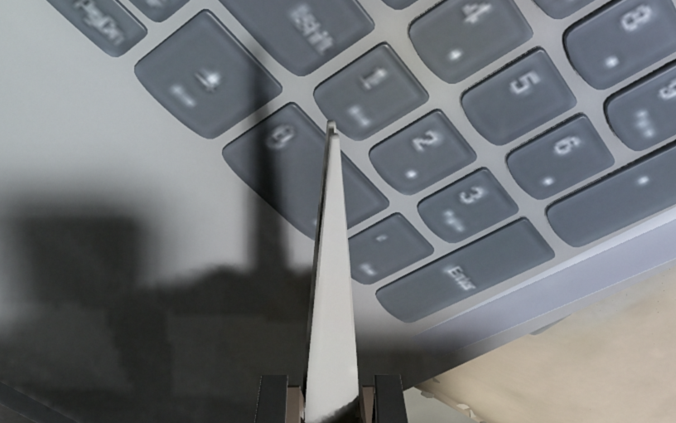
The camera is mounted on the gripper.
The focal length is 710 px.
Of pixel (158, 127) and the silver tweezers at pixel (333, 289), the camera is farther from pixel (158, 127).
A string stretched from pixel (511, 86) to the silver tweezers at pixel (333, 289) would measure 1.8 inches.
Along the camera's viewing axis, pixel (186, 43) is 4.3 inches out.
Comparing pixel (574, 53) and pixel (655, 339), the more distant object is pixel (655, 339).
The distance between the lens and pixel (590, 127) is 4.7 inches.
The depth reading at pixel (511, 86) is 4.5 inches.
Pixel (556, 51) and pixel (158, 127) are 2.6 inches apart.
